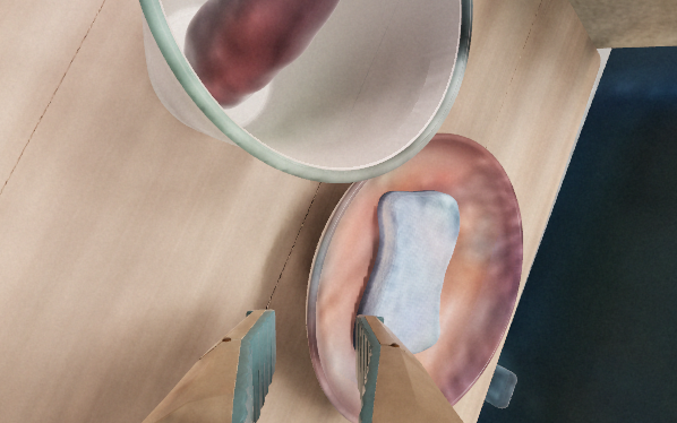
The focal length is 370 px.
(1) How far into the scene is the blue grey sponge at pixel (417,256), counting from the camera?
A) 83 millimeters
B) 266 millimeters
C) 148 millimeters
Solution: B) 266 millimeters
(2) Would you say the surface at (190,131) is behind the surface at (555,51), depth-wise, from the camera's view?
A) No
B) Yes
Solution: A) No
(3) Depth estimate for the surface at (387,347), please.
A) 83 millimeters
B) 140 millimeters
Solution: B) 140 millimeters
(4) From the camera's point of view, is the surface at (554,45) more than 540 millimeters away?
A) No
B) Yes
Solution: A) No
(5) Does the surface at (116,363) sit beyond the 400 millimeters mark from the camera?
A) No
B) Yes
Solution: A) No
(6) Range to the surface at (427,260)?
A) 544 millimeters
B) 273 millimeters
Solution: B) 273 millimeters
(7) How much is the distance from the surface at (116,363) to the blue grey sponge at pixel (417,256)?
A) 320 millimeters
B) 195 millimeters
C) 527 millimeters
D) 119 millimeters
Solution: B) 195 millimeters
